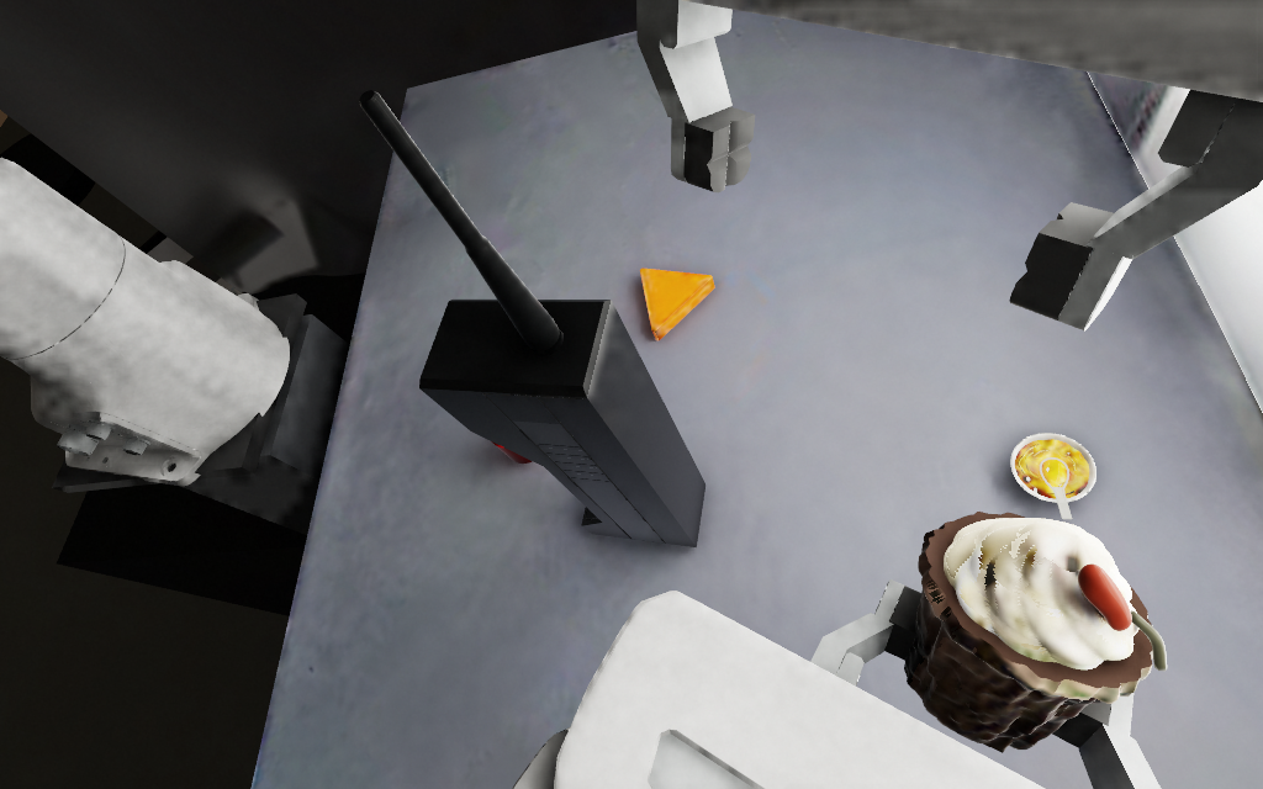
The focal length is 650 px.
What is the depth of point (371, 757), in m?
0.391
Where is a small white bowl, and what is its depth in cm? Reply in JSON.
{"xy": [1052, 476], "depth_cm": 34.5}
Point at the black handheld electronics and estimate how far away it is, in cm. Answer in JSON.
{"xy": [601, 401], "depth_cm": 23.5}
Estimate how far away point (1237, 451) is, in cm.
34.1
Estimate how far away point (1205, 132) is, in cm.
9.7
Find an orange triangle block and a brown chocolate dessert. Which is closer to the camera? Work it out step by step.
Orange triangle block: pixel (664, 296), depth ≈ 47.3 cm
Brown chocolate dessert: pixel (989, 674), depth ≈ 17.4 cm
Depths: 17.4 < 47.3
Answer: brown chocolate dessert
